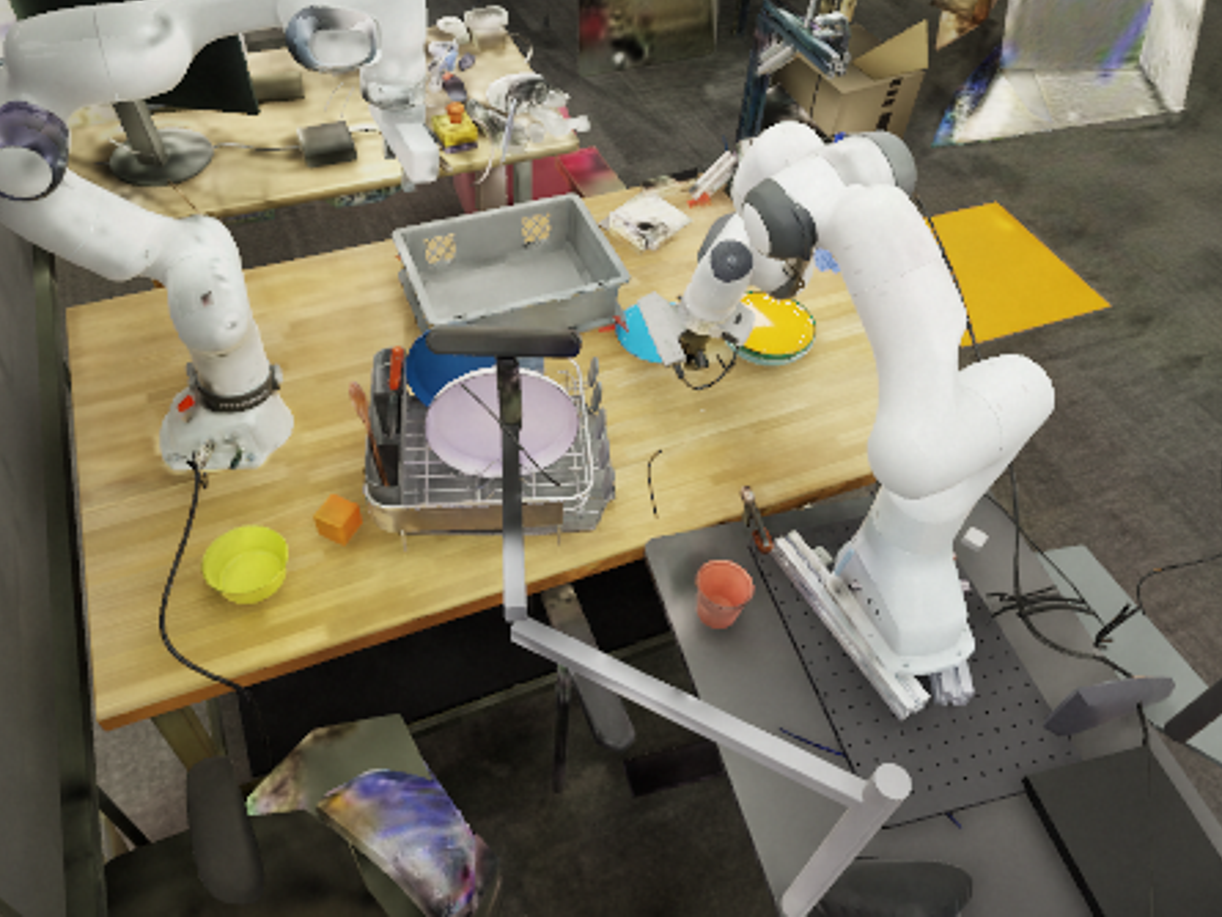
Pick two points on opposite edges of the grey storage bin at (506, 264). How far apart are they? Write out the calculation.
Actual size ≈ 42.9 cm
Edge pixels: (406, 297), (617, 254)
Size in pixels = √((617 - 406)² + (297 - 254)²) = 215 px
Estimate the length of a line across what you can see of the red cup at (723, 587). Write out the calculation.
Actual size ≈ 9.8 cm
Edge pixels: (723, 560), (723, 628)
Size in pixels = 628 - 560 = 68 px
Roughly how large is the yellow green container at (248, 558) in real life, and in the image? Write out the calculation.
Actual size ≈ 12.2 cm
Edge pixels: (219, 591), (277, 534)
Size in pixels = √((277 - 219)² + (591 - 534)²) = 81 px
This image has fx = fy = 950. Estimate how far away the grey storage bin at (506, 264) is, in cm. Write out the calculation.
Distance from the camera = focal length · actual size / size in pixels = 950 · 42.9 / 215 = 189.6 cm
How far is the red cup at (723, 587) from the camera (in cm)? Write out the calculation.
Distance from the camera = focal length · actual size / size in pixels = 950 · 9.8 / 68 = 136.9 cm
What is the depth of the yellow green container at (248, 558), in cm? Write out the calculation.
Distance from the camera = focal length · actual size / size in pixels = 950 · 12.2 / 81 = 143.1 cm
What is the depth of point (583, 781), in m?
2.012
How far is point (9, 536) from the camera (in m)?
1.522
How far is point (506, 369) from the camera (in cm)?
107.5
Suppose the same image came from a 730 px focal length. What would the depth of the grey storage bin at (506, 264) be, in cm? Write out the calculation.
Distance from the camera = focal length · actual size / size in pixels = 730 · 42.9 / 215 = 145.7 cm
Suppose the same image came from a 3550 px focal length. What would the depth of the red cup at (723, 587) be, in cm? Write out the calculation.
Distance from the camera = focal length · actual size / size in pixels = 3550 · 9.8 / 68 = 511.6 cm
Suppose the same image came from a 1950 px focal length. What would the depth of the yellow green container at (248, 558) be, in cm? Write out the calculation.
Distance from the camera = focal length · actual size / size in pixels = 1950 · 12.2 / 81 = 293.7 cm
